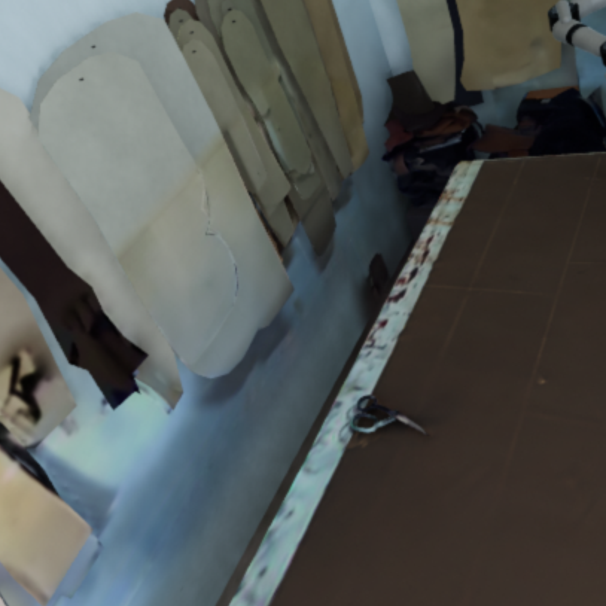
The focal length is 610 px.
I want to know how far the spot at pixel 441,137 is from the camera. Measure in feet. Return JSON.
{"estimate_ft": 10.4}

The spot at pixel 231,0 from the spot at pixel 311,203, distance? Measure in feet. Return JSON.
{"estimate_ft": 3.0}

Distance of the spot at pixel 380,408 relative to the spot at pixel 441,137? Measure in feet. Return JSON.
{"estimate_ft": 6.4}

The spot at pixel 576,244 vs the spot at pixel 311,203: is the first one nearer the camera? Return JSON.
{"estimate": true}

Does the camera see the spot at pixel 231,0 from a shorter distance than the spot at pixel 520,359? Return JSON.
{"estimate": false}

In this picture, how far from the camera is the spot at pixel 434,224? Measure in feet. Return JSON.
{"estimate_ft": 7.3}

